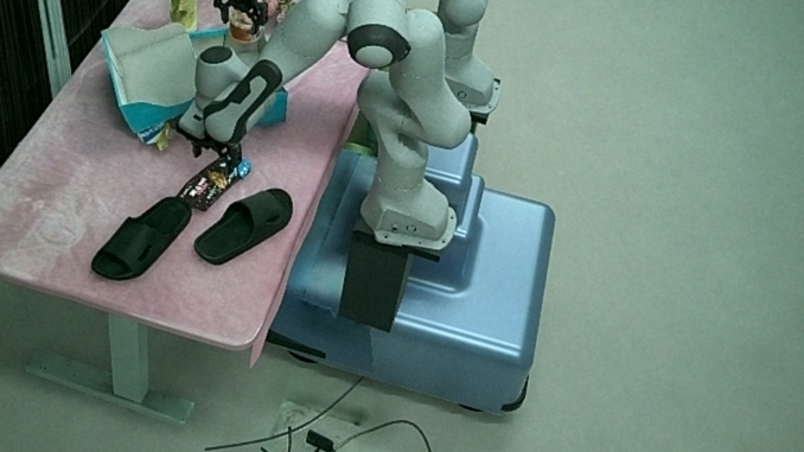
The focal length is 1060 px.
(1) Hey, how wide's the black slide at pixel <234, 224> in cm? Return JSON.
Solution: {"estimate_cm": 11}
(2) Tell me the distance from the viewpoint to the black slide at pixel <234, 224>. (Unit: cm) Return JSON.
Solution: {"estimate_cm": 240}
